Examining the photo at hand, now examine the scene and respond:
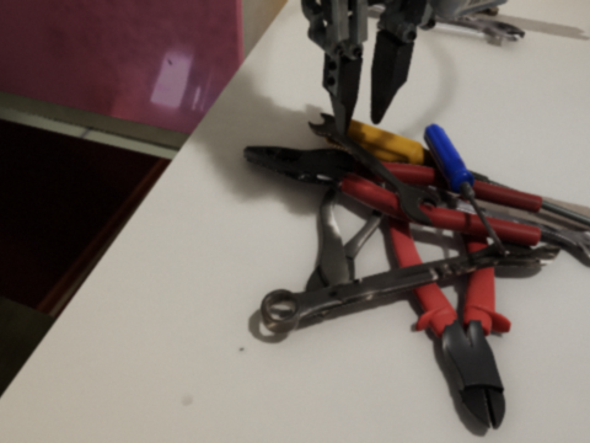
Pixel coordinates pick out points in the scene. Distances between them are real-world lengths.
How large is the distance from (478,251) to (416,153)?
88 millimetres

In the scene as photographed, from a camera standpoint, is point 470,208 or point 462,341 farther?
point 470,208

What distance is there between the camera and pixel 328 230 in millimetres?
338

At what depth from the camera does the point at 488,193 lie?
34.4 centimetres

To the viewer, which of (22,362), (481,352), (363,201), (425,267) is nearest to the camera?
(481,352)

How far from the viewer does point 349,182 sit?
1.155 ft

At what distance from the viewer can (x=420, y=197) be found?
0.33m

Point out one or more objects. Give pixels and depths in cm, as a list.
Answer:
- blue handled screwdriver (455,180): 33.2 cm
- slip joint pliers (336,257): 32.1 cm
- red handled combination pliers (322,171): 36.1 cm
- red handled side cutters (464,361): 27.4 cm
- large dark open spanner (418,217): 32.0 cm
- dark ring spanner (322,300): 28.7 cm

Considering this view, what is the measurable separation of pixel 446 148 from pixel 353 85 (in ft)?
0.26

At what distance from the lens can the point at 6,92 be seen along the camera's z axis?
94.8 centimetres

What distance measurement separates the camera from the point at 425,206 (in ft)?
1.09

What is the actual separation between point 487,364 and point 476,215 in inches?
3.57

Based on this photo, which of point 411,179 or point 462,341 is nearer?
point 462,341

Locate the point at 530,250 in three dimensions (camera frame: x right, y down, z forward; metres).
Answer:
(0.135, 0.016, 0.320)

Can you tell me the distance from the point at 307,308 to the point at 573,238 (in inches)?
6.93

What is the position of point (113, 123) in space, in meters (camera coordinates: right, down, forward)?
(-0.298, -0.161, 0.919)

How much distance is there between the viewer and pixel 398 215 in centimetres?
33.7

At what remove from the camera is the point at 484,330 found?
0.29 meters
